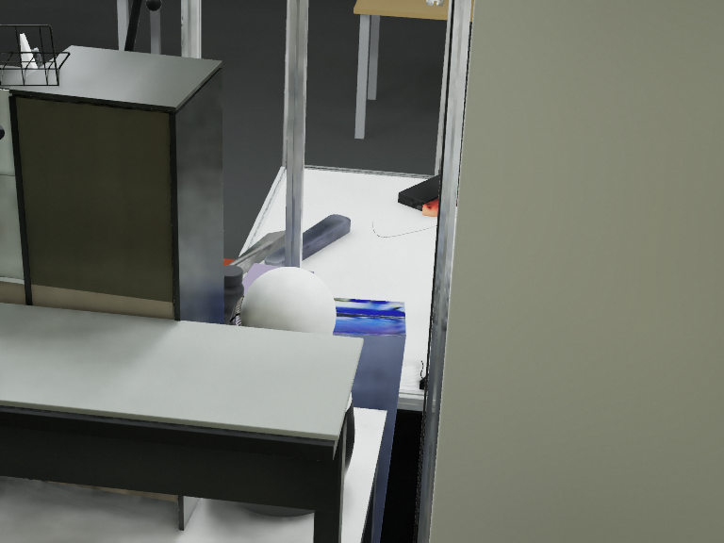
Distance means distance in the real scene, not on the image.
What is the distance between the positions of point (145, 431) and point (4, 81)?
698 millimetres

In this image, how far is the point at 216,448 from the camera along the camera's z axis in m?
2.15

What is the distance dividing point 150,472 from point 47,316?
1.207ft

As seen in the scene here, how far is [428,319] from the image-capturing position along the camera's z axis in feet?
12.54

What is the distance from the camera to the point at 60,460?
91.64 inches

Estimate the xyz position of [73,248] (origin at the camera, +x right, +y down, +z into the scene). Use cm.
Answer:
(-53.0, -4.2, 243.8)

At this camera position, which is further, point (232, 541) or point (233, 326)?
point (232, 541)

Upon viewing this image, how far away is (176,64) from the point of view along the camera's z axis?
98.34 inches

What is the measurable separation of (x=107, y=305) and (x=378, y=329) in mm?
853

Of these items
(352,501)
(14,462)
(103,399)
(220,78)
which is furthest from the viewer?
(352,501)

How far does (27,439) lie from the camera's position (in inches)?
91.24

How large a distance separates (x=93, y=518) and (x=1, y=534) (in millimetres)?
182

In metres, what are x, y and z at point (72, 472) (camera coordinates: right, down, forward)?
(-0.509, 0.353, 2.336)

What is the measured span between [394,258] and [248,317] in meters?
1.63

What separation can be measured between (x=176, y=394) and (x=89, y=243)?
1.241ft

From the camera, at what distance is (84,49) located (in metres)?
2.56

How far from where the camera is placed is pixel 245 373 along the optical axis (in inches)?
90.37

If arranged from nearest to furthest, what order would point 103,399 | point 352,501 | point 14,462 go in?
point 103,399
point 14,462
point 352,501

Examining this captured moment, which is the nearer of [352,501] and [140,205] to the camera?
[140,205]

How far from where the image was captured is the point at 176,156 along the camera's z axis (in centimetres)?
231.8

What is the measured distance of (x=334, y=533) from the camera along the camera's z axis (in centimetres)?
232.3

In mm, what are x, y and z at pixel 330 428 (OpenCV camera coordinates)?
(-51, 254, 2150)
